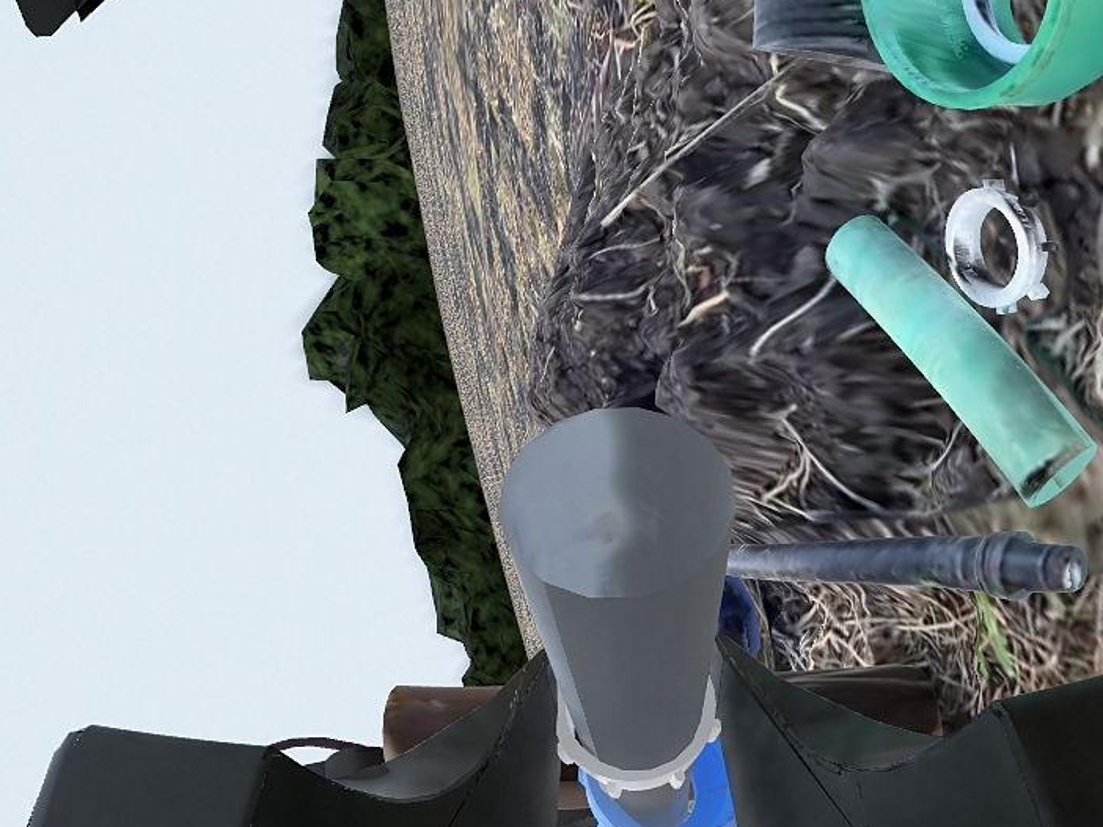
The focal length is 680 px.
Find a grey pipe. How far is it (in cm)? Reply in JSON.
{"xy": [660, 529], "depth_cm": 10.2}
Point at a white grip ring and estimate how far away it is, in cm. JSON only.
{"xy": [644, 782], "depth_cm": 12.3}
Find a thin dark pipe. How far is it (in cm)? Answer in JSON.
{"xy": [1029, 565], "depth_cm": 16.5}
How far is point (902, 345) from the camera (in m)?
0.197
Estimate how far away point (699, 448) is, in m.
0.082
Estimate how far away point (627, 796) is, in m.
0.147
